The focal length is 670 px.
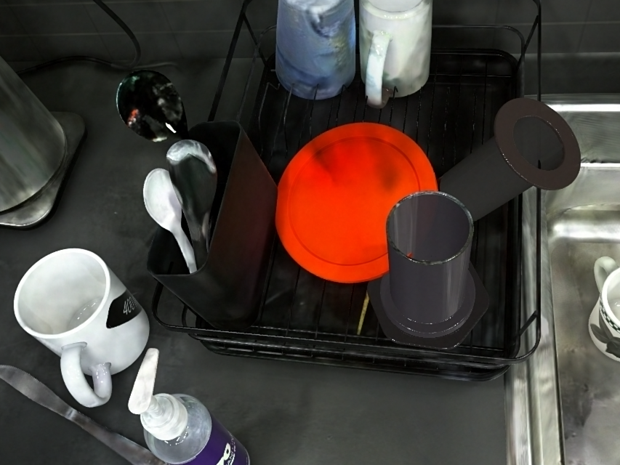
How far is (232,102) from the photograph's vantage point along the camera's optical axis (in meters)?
0.814

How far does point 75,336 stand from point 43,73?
460mm

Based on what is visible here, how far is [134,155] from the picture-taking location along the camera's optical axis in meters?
0.793

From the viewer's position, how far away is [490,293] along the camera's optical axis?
620 millimetres

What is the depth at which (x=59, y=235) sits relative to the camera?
74.9 cm

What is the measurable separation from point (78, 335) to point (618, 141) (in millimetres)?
573

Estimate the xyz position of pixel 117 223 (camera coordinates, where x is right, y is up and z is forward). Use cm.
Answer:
(-21.4, 1.0, 74.6)

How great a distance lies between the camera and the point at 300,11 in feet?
2.058

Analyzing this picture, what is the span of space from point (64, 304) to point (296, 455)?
27.0cm

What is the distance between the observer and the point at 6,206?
0.743 meters

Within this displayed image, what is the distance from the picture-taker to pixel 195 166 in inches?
20.73

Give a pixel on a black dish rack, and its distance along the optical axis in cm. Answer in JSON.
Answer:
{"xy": [498, 360], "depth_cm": 48.2}

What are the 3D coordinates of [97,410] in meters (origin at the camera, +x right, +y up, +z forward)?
(-0.202, -0.169, 0.638)

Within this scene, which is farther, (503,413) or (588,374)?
(588,374)

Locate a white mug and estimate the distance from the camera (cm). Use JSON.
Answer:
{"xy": [64, 314], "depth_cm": 66.4}

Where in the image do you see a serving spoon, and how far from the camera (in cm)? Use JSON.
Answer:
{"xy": [151, 107], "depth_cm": 56.1}

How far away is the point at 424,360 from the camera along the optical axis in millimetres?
533

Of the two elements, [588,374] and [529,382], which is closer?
[529,382]

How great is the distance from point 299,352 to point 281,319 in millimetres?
40

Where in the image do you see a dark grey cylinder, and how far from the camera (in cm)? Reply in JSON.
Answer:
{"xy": [433, 290], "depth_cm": 50.8}

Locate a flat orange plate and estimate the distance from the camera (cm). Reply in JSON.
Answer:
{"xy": [331, 176], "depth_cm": 64.0}

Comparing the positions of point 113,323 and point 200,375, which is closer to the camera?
point 113,323
